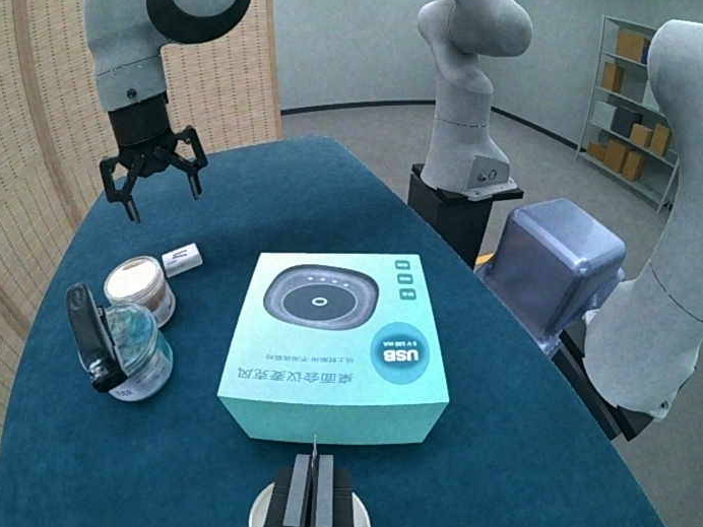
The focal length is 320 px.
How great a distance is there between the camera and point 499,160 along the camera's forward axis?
1.936 feet

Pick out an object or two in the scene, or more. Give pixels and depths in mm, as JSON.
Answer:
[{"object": "small white box", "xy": [181, 259], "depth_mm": 439}, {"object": "black stapler", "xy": [98, 351], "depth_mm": 212}, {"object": "teal box", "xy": [304, 332], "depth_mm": 245}, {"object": "clear jar", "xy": [142, 382], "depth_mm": 262}]

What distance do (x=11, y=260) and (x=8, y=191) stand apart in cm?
22.5

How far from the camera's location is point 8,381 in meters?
0.504

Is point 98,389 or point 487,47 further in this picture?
point 487,47

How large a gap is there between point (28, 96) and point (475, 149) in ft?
4.532

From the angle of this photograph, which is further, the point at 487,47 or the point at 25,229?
the point at 25,229

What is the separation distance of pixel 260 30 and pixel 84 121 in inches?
29.80

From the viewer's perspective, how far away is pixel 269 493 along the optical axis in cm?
16.2

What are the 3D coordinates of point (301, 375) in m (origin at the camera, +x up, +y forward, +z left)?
(-0.079, 0.216, 0.035)

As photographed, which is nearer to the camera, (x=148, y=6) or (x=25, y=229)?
(x=148, y=6)

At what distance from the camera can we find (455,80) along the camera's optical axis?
19.23 inches

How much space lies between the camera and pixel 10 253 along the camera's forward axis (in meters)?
0.606

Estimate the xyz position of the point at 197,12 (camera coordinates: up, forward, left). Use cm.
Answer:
(21.3, 19.0, 12.9)

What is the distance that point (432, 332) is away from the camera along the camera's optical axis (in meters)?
0.245

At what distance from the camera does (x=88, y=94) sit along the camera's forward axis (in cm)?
75.1

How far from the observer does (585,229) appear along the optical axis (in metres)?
0.489

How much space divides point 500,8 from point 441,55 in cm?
15.9
